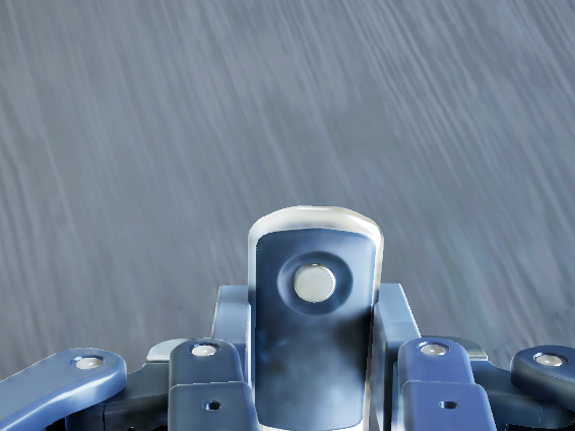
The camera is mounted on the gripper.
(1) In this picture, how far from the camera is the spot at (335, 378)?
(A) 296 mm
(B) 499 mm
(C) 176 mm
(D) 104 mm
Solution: C
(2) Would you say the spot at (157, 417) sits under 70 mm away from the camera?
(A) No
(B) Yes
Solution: A
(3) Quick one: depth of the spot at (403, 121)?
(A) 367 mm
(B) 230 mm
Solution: A
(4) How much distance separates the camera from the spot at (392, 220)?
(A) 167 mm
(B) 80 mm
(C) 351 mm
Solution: C
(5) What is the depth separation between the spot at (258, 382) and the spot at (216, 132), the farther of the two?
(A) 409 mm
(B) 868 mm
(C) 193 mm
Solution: C
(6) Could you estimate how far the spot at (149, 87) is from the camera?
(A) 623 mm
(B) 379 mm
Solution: B
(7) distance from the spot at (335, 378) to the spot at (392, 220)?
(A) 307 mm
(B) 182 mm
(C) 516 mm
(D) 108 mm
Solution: B
